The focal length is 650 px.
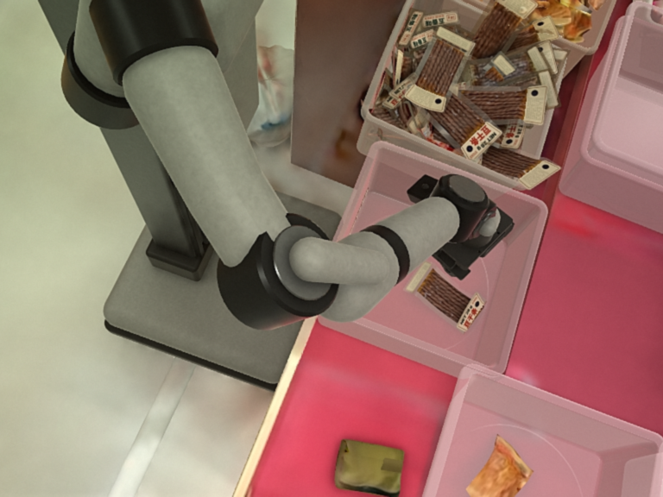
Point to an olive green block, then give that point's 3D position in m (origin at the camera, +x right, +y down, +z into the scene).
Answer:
(367,466), at (0.053, 0.324, 0.957)

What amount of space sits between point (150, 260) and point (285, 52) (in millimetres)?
796

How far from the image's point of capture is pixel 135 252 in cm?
159.9

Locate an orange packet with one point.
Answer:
[508, 468]

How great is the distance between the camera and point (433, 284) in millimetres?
1075

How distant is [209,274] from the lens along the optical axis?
1.586 meters

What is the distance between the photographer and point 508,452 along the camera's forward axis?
3.240 feet

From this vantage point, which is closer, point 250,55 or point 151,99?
point 151,99

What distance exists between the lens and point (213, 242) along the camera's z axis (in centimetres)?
52.2

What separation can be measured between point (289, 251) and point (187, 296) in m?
1.098

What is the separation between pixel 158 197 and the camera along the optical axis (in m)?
1.223

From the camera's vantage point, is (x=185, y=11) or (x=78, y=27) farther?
(x=78, y=27)

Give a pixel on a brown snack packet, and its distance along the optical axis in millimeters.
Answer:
(442, 53), 1075 millimeters

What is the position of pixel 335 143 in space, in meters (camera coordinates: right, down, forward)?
(0.011, -0.282, 1.736)

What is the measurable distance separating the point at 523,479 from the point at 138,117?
780 millimetres

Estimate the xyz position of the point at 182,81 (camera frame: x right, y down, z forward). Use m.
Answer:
(-0.113, -0.127, 0.494)

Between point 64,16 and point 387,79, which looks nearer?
point 64,16

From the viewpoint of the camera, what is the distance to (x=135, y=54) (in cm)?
49.1

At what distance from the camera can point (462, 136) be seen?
1.053m

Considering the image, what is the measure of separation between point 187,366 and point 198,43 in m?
1.297
